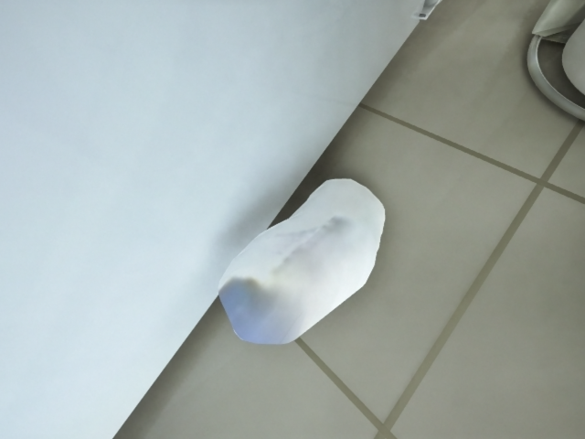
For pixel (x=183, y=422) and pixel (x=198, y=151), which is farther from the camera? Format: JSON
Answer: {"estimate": "pixel (x=183, y=422)"}
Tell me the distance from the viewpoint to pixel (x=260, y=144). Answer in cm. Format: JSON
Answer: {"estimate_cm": 10.2}
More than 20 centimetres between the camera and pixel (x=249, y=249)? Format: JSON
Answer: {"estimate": false}
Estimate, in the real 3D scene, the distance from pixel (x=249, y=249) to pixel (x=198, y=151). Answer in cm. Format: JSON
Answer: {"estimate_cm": 4.5}
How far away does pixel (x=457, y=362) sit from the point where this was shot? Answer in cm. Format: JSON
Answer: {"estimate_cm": 12.4}
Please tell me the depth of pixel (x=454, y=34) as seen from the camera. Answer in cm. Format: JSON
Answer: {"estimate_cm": 20.4}
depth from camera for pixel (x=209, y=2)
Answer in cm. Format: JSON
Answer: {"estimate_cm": 5.8}
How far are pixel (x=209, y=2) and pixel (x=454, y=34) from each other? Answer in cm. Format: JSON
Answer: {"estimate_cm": 22.6}
